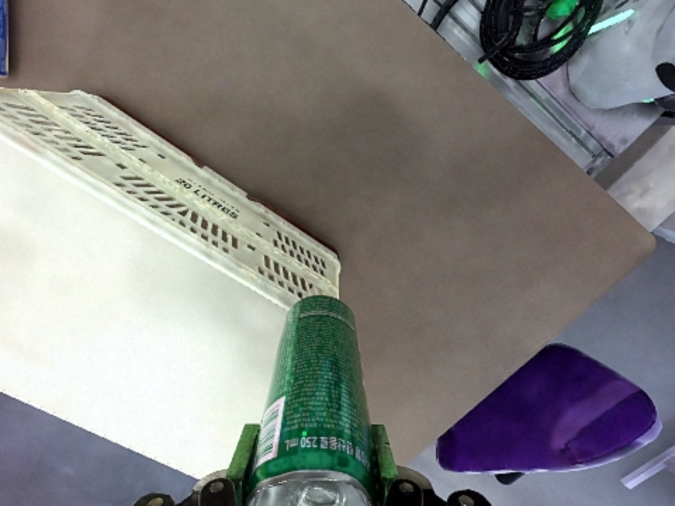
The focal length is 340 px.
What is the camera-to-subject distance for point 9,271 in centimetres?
27.6

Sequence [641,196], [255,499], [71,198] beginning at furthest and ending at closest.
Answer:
[641,196] → [71,198] → [255,499]

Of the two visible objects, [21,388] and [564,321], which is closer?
[21,388]

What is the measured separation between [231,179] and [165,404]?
0.283 m

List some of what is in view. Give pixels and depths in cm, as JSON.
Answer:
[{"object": "green drink can", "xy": [326, 375], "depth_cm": 15.7}, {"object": "cream basket", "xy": [65, 322], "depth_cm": 29.5}]

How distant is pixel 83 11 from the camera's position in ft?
1.265

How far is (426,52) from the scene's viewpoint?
0.412 meters

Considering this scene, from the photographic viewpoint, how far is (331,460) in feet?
0.394

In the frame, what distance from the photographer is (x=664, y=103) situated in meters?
0.503

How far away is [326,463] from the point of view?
0.391 feet

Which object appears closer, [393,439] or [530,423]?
[393,439]

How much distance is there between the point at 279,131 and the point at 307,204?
0.337 feet

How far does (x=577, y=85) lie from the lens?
0.519 m

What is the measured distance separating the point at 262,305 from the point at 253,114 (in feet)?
0.872

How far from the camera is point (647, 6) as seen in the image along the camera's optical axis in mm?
416

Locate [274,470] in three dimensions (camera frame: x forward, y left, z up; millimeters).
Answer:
(120, 22, -77)

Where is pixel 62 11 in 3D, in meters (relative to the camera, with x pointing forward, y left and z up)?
(0.385, 0.321, 0.281)

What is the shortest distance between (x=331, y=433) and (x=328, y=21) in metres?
0.433
